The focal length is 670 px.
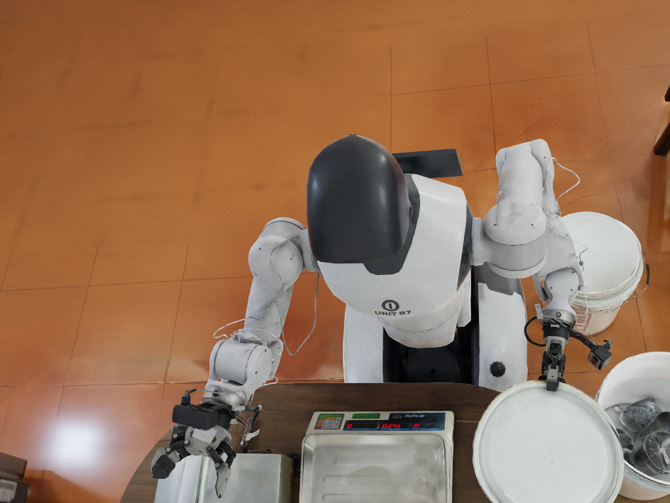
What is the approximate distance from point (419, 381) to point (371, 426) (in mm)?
705

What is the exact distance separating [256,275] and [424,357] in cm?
101.3

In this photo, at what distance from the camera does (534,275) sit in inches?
62.44

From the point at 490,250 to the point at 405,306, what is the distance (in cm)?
19.6

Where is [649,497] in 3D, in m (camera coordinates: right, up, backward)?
(0.799, -0.624, -1.699)

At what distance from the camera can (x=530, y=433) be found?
1472 mm

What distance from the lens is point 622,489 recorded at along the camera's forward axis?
5.604 ft

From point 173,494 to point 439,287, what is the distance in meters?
0.788

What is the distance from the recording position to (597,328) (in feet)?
7.830

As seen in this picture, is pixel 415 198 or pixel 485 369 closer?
pixel 415 198

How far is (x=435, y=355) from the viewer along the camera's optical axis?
2245mm

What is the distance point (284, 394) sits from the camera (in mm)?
1748

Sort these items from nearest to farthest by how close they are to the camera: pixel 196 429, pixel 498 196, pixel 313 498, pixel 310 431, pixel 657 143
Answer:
pixel 196 429
pixel 498 196
pixel 313 498
pixel 310 431
pixel 657 143

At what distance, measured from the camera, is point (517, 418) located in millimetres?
1489

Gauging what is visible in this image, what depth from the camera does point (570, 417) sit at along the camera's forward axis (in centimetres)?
146.9

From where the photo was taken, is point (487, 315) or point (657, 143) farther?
point (657, 143)

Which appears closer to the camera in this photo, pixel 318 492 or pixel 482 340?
pixel 318 492

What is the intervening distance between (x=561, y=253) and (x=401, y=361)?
0.991 meters

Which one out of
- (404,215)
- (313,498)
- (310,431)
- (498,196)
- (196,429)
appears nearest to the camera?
(404,215)

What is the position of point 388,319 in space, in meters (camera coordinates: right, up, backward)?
(0.129, -0.163, -1.614)

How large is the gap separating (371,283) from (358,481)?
49.7cm

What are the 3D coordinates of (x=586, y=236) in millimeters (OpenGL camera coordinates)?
(829, 51, -2204)

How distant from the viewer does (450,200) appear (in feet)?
4.144
